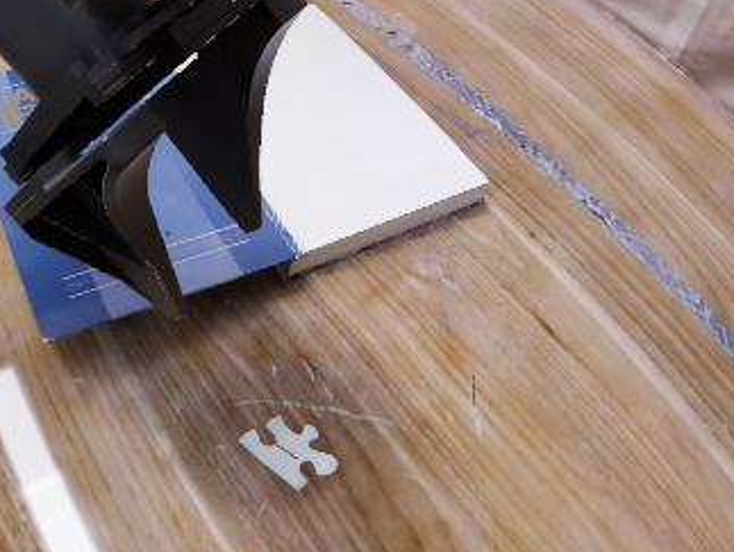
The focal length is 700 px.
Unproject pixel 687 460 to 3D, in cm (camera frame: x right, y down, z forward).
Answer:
(20.8, 11.4, 40.5)

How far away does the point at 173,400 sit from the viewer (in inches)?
14.40

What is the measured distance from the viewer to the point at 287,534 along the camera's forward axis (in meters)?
0.335

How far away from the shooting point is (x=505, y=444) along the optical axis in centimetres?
38.9

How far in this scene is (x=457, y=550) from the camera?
0.347 meters

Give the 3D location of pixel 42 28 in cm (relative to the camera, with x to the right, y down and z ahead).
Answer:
(-10.4, -8.3, 20.0)

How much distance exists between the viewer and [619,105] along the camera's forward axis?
0.612 meters

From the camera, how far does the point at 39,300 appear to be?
345mm

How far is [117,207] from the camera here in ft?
0.683

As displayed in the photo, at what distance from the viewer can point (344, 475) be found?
1.182 ft

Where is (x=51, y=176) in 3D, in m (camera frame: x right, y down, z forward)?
(-0.105, -0.034, 0.215)

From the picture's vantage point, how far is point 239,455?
35.5 centimetres
